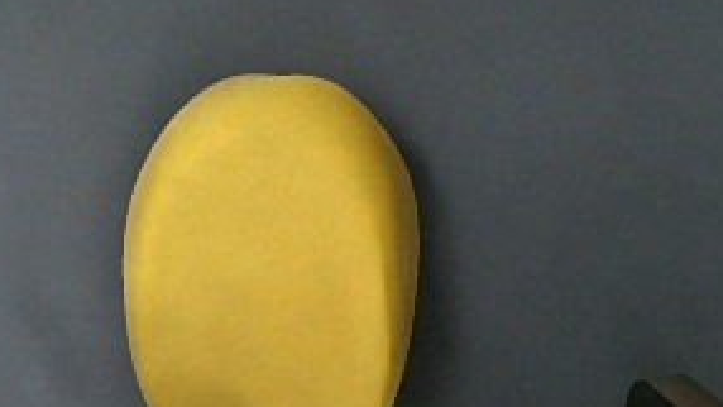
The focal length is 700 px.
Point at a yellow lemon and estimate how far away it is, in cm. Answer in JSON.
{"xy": [279, 345], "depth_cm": 11.1}
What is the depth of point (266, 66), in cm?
16.1
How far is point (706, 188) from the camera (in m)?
0.15
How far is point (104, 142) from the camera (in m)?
0.16
